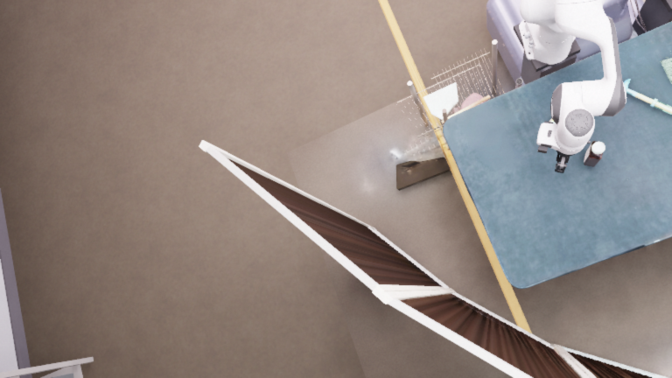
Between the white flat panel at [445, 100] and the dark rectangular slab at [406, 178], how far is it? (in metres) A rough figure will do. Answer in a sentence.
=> The distance of the dark rectangular slab at [406, 178] from the white flat panel at [445, 100] is about 0.6 m.
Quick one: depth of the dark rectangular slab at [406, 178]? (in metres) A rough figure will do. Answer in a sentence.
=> The depth of the dark rectangular slab at [406, 178] is 2.7 m.
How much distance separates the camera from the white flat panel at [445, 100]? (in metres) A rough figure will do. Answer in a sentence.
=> Seen from the camera, the white flat panel at [445, 100] lies at a depth of 2.3 m.
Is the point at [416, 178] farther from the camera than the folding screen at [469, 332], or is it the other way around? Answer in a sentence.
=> For the point at [416, 178] versus the folding screen at [469, 332], the deeper object is the point at [416, 178].
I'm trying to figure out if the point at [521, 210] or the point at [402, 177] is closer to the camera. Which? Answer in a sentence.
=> Comparing the point at [521, 210] and the point at [402, 177], the smaller distance from the camera belongs to the point at [521, 210].
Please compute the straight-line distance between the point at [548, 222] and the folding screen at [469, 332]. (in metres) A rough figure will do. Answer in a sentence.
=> The distance separating the point at [548, 222] and the folding screen at [469, 332] is roughly 0.9 m.
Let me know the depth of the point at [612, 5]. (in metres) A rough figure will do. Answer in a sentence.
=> Along the camera's viewing axis, the point at [612, 5] is 1.9 m out.
